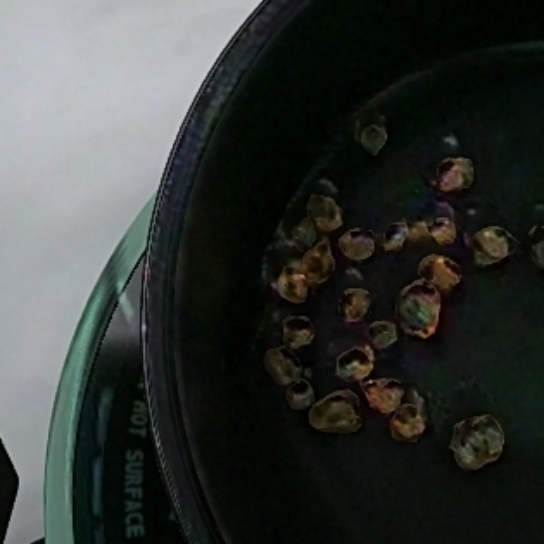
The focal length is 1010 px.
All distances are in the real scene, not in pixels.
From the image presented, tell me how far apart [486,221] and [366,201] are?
0.033 metres

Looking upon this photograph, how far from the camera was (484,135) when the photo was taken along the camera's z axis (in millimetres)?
274

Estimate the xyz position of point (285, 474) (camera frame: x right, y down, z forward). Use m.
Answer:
(0.004, 0.050, 0.261)

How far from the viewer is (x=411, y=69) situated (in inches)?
10.72

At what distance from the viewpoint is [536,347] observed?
0.870 ft

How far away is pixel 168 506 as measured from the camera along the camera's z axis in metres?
0.273

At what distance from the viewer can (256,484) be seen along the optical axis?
0.251 meters

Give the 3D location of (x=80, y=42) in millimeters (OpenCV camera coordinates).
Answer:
(-72, -87, 385)

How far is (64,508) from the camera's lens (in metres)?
0.277

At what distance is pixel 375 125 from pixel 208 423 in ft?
0.312

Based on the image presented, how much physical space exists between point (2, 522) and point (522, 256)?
18.0 cm

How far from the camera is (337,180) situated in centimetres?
27.5

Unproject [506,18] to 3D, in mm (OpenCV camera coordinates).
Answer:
(64, -69, 267)

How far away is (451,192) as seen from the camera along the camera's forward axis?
0.273m

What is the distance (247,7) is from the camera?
0.380 meters
